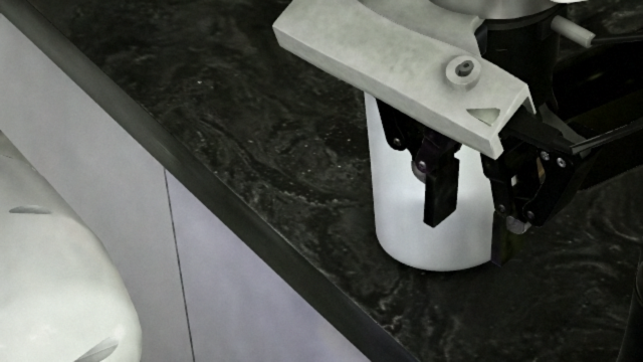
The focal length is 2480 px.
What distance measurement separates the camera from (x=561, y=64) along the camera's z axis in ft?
5.94

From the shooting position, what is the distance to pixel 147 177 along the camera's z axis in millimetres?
1900

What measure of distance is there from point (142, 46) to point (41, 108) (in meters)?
0.21

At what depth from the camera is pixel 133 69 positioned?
185.4 centimetres

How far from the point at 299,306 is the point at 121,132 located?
0.881ft

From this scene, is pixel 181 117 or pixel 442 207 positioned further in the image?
pixel 181 117

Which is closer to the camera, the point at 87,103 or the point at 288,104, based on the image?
the point at 288,104

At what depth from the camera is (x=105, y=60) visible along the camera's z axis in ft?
6.13

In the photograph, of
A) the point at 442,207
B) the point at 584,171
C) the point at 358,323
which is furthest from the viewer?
the point at 358,323

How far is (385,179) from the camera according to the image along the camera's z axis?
1.59m

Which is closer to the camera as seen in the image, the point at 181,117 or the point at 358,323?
the point at 358,323

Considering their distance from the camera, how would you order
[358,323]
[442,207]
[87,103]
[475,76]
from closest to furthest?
[475,76], [442,207], [358,323], [87,103]

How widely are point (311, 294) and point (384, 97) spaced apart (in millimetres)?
478

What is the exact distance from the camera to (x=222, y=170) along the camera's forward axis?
1.73 m

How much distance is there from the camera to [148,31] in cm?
189.7

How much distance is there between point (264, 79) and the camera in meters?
1.82

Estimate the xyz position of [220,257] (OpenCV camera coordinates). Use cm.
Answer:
(-7.4, 5.6, 182.4)

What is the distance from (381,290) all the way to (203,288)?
0.31 metres

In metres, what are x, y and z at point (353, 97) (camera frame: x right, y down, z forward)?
(0.023, -0.061, 1.795)

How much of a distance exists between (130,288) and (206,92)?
276 mm

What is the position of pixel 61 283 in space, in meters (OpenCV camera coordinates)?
(-0.116, 0.045, 1.107)

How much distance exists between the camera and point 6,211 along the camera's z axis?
1138 mm

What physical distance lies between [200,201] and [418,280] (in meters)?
0.26
